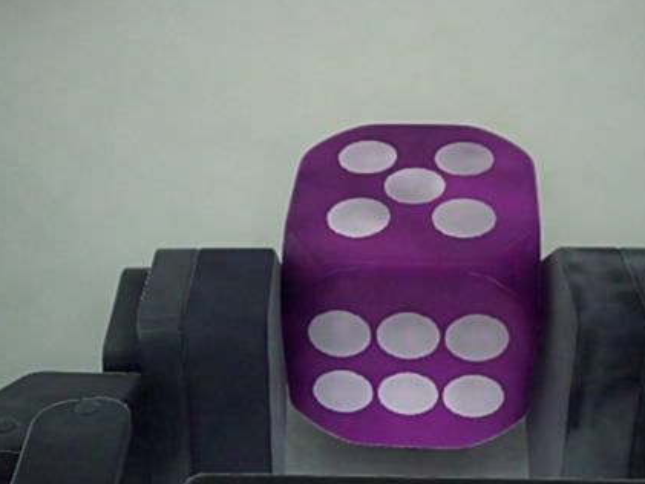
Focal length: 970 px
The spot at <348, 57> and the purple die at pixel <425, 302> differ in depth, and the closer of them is the purple die at pixel <425, 302>.
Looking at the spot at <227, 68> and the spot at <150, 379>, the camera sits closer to the spot at <150, 379>.
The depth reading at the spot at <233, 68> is 241 millimetres.
